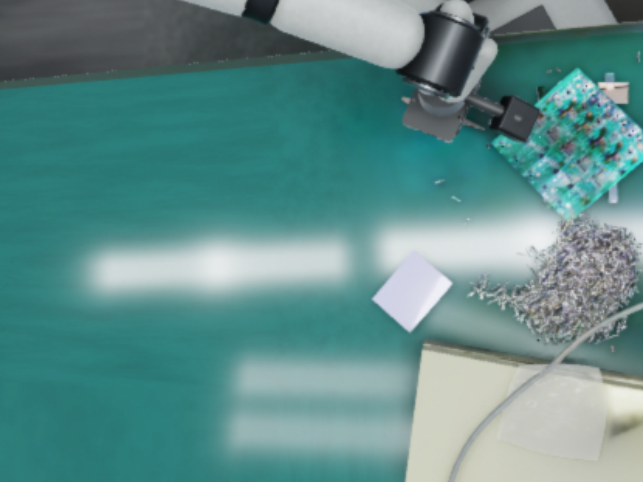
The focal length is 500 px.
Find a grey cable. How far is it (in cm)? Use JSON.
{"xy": [499, 409], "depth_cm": 58.5}
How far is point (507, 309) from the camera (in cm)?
67.4
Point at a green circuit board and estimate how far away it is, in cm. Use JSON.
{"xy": [557, 137], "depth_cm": 66.4}
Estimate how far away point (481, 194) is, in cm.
68.7
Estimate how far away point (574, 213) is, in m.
0.655
